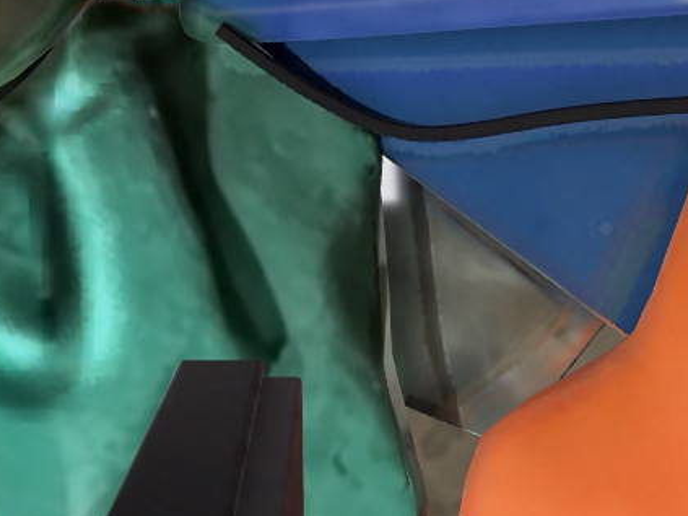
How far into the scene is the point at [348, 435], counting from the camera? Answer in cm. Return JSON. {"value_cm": 32.7}
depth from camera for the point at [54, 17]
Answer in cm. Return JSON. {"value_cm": 34.3}
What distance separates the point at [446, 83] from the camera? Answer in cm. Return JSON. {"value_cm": 33.0}
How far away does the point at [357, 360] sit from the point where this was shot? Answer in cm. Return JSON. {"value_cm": 32.8}
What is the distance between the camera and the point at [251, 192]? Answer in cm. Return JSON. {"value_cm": 33.2}
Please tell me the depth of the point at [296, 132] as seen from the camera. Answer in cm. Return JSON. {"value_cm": 33.3}
